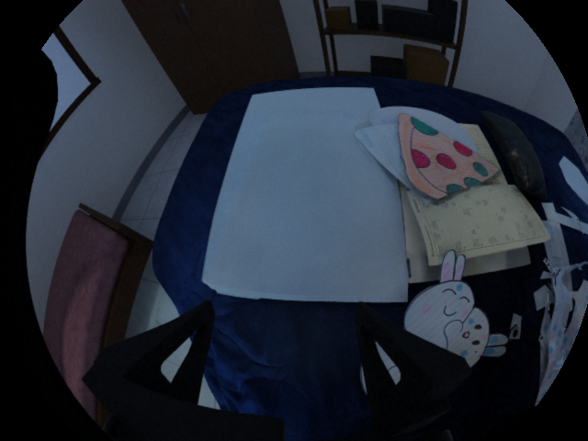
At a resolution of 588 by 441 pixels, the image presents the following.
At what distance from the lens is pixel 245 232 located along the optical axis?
0.722ft

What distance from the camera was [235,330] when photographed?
19.8cm

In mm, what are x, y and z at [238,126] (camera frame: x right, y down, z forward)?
(-98, -165, 336)

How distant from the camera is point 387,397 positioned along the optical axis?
63 mm

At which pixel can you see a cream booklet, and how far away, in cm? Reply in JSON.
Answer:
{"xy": [447, 222], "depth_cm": 18.0}

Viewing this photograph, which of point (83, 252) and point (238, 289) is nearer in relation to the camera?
point (238, 289)

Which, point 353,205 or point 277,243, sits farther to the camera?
point 353,205

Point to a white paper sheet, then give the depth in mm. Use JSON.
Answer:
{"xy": [463, 135], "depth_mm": 259}

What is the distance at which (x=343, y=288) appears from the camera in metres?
0.202

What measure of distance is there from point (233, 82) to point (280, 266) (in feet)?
5.475

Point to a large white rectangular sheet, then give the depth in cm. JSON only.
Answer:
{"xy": [340, 222], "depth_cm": 22.9}

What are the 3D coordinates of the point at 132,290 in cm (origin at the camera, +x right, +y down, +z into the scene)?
(-83.7, 36.5, 82.6)

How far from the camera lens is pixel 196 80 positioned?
53.83 inches

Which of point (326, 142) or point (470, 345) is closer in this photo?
point (470, 345)

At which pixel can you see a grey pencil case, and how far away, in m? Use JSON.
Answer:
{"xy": [521, 165], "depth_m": 0.161}

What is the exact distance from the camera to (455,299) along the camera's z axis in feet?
0.492

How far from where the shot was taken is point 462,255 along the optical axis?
15.3 centimetres

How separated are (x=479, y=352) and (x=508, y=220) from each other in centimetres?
15.6

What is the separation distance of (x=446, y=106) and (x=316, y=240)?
0.392 meters

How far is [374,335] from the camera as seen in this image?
8.7 cm

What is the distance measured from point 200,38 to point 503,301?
73.29 inches
